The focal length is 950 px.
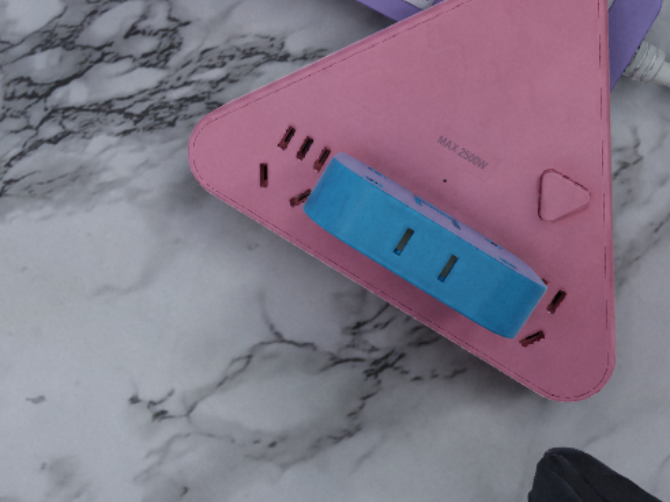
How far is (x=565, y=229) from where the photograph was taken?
0.288m

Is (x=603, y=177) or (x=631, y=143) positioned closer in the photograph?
(x=603, y=177)

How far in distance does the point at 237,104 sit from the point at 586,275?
0.119m

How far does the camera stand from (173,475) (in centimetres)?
32.2

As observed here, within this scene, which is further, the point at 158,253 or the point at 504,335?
the point at 158,253

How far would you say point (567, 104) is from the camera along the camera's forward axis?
27.9 cm

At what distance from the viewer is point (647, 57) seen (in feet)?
1.038

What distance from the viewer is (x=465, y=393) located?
32.9cm

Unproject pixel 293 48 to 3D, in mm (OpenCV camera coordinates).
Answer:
(-15, -72, 337)

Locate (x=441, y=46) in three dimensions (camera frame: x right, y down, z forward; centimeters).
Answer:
(3.1, -6.0, 28.0)

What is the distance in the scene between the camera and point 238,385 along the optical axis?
32.6cm

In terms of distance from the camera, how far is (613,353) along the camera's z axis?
0.295 m

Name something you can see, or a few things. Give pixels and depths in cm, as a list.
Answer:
- blue plug (436,245): 23.6 cm

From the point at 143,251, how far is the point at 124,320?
0.081 ft

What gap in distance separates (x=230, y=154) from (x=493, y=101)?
8.2 cm

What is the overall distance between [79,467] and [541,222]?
17.3 centimetres

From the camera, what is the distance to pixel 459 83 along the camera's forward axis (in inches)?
11.09

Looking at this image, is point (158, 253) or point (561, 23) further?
point (158, 253)
